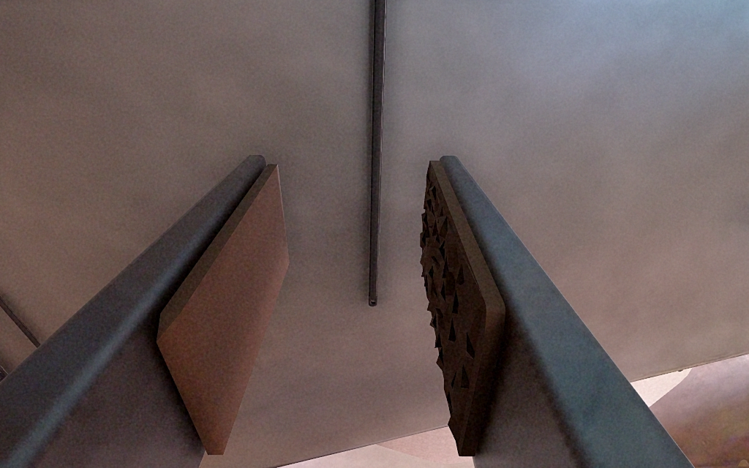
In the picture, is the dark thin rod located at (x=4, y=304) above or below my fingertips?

Below

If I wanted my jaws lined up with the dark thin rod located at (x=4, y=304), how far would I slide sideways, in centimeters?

Left 12 cm

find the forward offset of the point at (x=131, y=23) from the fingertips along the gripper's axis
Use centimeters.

About 3 cm

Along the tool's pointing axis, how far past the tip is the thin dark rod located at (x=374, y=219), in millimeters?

About 24 mm

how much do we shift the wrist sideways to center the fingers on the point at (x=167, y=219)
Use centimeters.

Left 6 cm

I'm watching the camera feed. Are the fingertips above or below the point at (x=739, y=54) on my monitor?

Below

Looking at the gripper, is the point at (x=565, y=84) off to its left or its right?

Right

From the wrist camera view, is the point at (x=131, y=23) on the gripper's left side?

Yes

